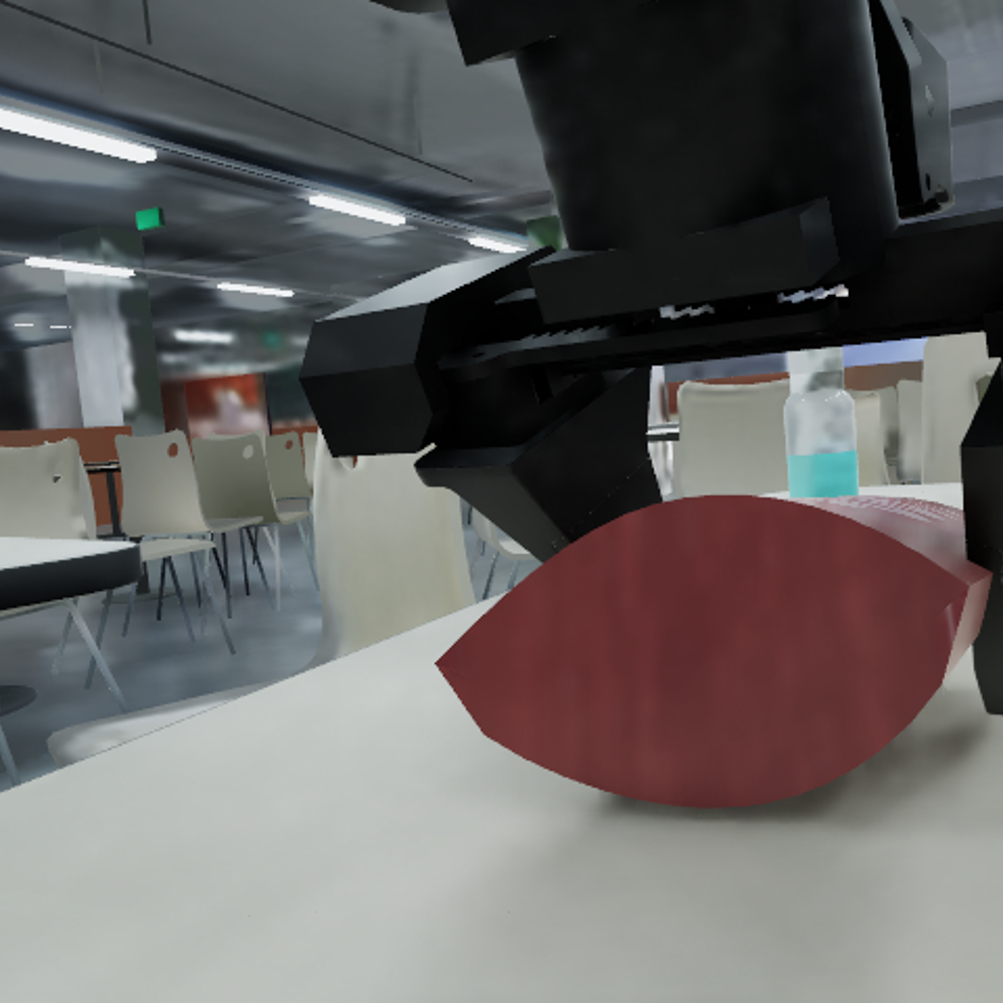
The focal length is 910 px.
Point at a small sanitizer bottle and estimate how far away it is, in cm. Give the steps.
Location: (832, 433)
Edges: (786, 437), (856, 432)
Apparent span = sqrt((856 - 786)^2 + (437 - 432)^2) = 70 px
Physical span: about 3.7 cm
Distance from the camera = focal length * physical span / apparent span = 910 * 3.7 / 70 = 48.1 cm
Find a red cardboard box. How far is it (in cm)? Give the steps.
Location: (623, 678)
Edges: (445, 651), (964, 651)
Apparent span = 964 - 445 = 519 px
Physical span: about 8.5 cm
Distance from the camera = focal length * physical span / apparent span = 910 * 8.5 / 519 = 14.9 cm
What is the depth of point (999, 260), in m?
0.139
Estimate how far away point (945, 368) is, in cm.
82.4
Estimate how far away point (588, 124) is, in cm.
13.5
